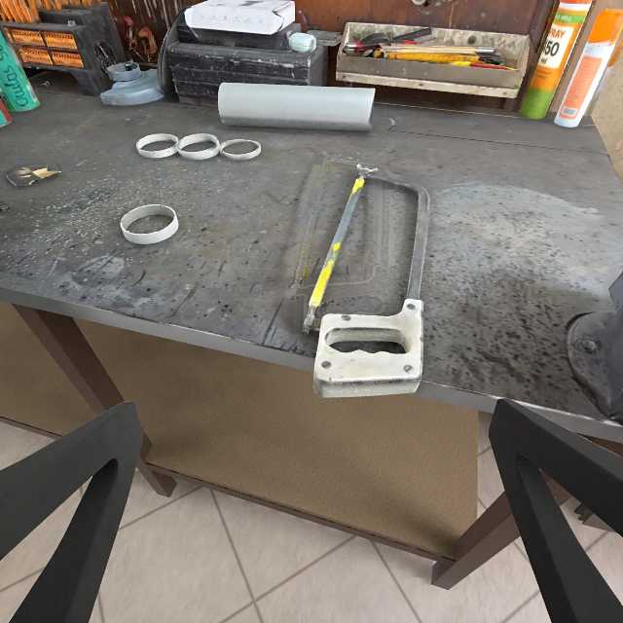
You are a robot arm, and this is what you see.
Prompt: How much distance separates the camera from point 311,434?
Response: about 104.2 cm

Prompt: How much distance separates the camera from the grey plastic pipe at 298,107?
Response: about 76.1 cm

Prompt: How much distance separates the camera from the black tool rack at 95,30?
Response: about 89.7 cm

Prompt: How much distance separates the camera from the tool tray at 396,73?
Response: about 82.3 cm

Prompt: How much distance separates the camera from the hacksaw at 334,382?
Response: about 36.1 cm

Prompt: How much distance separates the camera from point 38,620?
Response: about 8.1 cm

